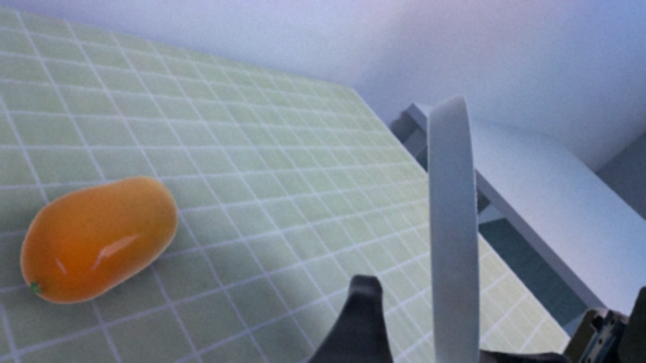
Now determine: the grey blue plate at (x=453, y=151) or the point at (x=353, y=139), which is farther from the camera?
The point at (x=353, y=139)
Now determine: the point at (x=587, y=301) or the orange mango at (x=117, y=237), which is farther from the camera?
The point at (x=587, y=301)
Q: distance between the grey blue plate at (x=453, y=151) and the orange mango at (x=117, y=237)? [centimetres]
19.6 centimetres
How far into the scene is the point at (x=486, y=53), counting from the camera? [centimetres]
112.0 centimetres
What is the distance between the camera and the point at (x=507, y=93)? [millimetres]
1417 millimetres
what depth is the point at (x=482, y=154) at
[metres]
1.132 metres
